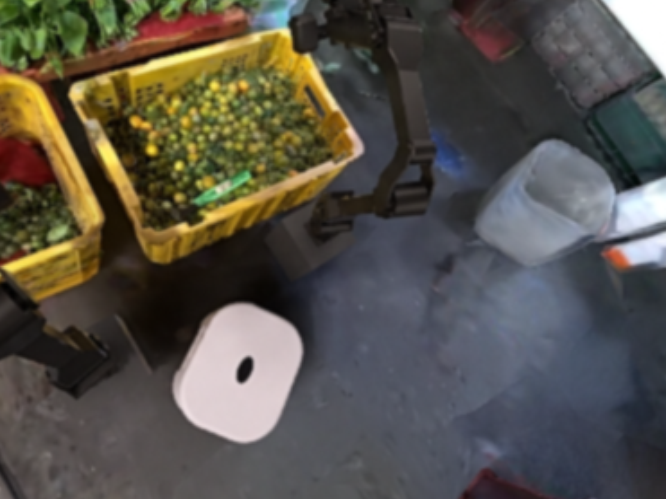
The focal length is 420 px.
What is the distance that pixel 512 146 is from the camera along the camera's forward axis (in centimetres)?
157.4

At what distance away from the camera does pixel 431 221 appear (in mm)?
1364

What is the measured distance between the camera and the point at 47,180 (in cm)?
94.3

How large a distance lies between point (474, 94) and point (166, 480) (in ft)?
5.113

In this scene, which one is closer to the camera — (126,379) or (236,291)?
(126,379)

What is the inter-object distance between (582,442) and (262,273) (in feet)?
3.601

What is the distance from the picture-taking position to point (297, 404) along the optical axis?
3.597 ft

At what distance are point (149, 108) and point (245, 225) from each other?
0.373 m

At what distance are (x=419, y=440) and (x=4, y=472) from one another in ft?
3.111

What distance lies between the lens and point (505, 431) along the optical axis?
50.18 inches

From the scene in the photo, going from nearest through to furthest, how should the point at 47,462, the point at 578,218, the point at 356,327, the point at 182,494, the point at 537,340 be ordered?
1. the point at 47,462
2. the point at 182,494
3. the point at 356,327
4. the point at 578,218
5. the point at 537,340

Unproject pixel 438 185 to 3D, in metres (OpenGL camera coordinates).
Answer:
(0.355, 0.220, -1.414)

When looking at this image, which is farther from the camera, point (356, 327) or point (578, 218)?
point (578, 218)

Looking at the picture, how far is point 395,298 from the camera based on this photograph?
125.5cm

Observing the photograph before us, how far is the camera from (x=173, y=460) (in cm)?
97.8

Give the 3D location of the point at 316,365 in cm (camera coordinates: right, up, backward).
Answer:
(-4.4, -29.9, -113.2)

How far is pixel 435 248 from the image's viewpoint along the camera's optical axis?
1.342 meters
